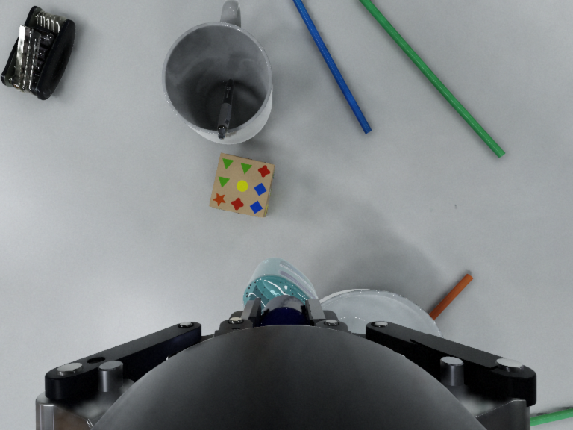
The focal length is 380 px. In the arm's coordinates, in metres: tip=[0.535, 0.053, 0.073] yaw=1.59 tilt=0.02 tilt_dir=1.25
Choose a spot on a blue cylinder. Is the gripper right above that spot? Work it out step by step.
Blue cylinder: pixel (301, 10)
Spot straight below the gripper: (284, 310)
Gap right in the image: about 0.022 m
Gap up in the image: about 0.268 m
Image right, in the arm's axes = (cos(yaw), sin(yaw)) = (cos(1.59), sin(1.59)) = (-0.019, 1.000)
Image up, in the arm's axes = (-sin(yaw), cos(yaw)) = (-1.000, -0.019)
Move = gap right * image right + gap up * image up = 0.022 * (-0.019, 1.000) + 0.268 * (-1.000, -0.019) = (-0.268, 0.017) m
Target = tip + move = (0.535, 0.053) + (-0.268, 0.017) = (0.267, 0.070) m
Length of the move = sqrt((-0.268)^2 + 0.017^2) = 0.269 m
Lined up (within 0.02 m)? 0.269 >= 0.02, so no
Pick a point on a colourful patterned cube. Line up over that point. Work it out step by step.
Colourful patterned cube: pixel (233, 178)
Spot straight below the gripper: (284, 310)
Gap right in the image: about -0.045 m
Gap up in the image: about 0.084 m
Image right, in the arm's axes = (cos(yaw), sin(yaw)) = (cos(1.59), sin(1.59)) = (-0.019, 1.000)
Image up, in the arm's axes = (-sin(yaw), cos(yaw)) = (-1.000, -0.019)
Move = gap right * image right + gap up * image up = -0.045 * (-0.019, 1.000) + 0.084 * (-1.000, -0.019) = (-0.083, -0.047) m
Target = tip + move = (0.535, 0.053) + (-0.083, -0.047) = (0.452, 0.006) m
Length of the move = sqrt((-0.083)^2 + (-0.047)^2) = 0.095 m
Lined up already (within 0.02 m)? 0.095 >= 0.02, so no
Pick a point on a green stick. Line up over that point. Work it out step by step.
Green stick: pixel (463, 115)
Spot straight below the gripper: (284, 310)
Gap right in the image: about 0.198 m
Gap up in the image: about 0.157 m
Image right, in the arm's axes = (cos(yaw), sin(yaw)) = (cos(1.59), sin(1.59)) = (-0.019, 1.000)
Image up, in the arm's axes = (-sin(yaw), cos(yaw)) = (-1.000, -0.019)
Move = gap right * image right + gap up * image up = 0.198 * (-0.019, 1.000) + 0.157 * (-1.000, -0.019) = (-0.161, 0.195) m
Target = tip + move = (0.535, 0.053) + (-0.161, 0.195) = (0.374, 0.248) m
Length of the move = sqrt((-0.161)^2 + 0.195^2) = 0.253 m
Lined up already (within 0.02 m)? 0.253 >= 0.02, so no
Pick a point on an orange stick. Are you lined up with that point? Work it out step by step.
Orange stick: pixel (445, 302)
Spot straight below the gripper: (284, 310)
Gap right in the image: about 0.178 m
Gap up in the image: about -0.047 m (as if seen from straight overhead; perspective puts the point's pixel above the landing spot)
Image right, in the arm's axes = (cos(yaw), sin(yaw)) = (cos(1.59), sin(1.59)) = (-0.019, 1.000)
Image up, in the arm's axes = (-sin(yaw), cos(yaw)) = (-1.000, -0.019)
Move = gap right * image right + gap up * image up = 0.178 * (-0.019, 1.000) + (-0.047) * (-1.000, -0.019) = (0.044, 0.179) m
Target = tip + move = (0.535, 0.053) + (0.044, 0.179) = (0.579, 0.232) m
Length of the move = sqrt(0.044^2 + 0.179^2) = 0.184 m
Lined up (within 0.02 m)? 0.184 >= 0.02, so no
